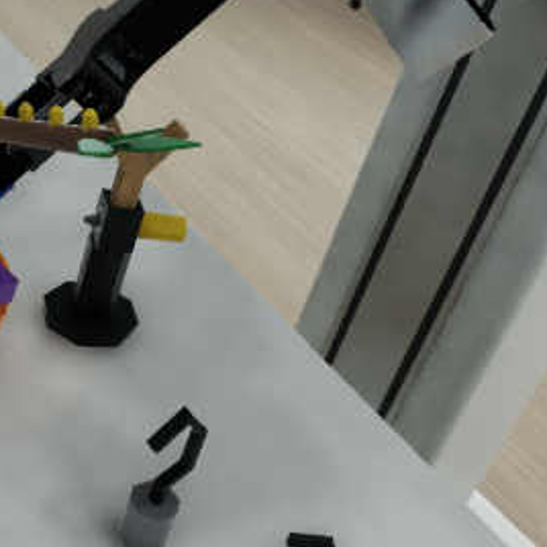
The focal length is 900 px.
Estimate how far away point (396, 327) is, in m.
0.819
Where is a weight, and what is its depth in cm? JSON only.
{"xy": [143, 527], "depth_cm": 37.9}
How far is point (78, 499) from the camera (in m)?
0.403
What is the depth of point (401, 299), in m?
0.813
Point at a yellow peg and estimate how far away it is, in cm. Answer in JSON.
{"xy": [178, 227], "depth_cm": 49.5}
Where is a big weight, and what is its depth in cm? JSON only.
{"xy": [301, 541], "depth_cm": 40.1}
